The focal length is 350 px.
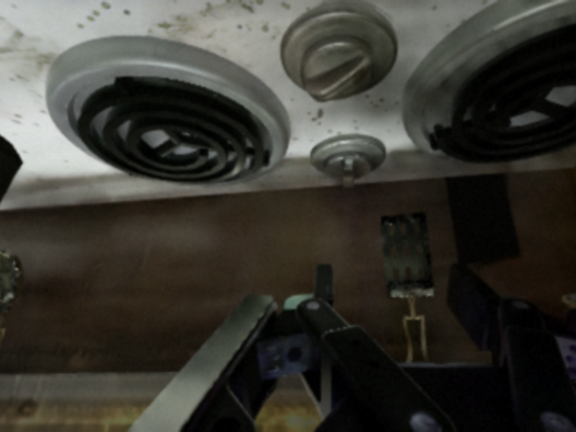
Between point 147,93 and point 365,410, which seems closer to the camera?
point 365,410

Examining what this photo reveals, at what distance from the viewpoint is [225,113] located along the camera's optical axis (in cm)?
18.0

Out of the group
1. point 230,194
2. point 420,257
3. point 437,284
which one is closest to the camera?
point 420,257

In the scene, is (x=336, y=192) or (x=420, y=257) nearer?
(x=420, y=257)

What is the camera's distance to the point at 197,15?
0.15 m

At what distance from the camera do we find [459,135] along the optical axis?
7.52 inches

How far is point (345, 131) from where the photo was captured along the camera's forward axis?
221 millimetres

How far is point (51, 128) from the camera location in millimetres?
227

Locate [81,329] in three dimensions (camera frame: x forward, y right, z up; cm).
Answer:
(30.3, -17.0, -9.4)

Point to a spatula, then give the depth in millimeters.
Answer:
(399, 239), 208 millimeters

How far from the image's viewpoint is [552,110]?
17.5cm

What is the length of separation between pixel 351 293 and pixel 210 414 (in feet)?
0.66

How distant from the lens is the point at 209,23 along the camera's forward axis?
0.15 metres

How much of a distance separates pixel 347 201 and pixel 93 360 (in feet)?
0.80

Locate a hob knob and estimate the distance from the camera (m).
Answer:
(356, 161), 0.234 m

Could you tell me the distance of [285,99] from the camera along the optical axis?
194 mm

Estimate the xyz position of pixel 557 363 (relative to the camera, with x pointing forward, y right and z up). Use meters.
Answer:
(0.077, 0.064, -0.035)

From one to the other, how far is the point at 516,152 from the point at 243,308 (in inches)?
7.76

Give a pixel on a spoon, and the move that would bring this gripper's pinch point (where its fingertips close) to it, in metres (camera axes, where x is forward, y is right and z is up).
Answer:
[5, 288], offset (0.111, -0.258, -0.024)

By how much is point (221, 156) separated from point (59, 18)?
97 mm
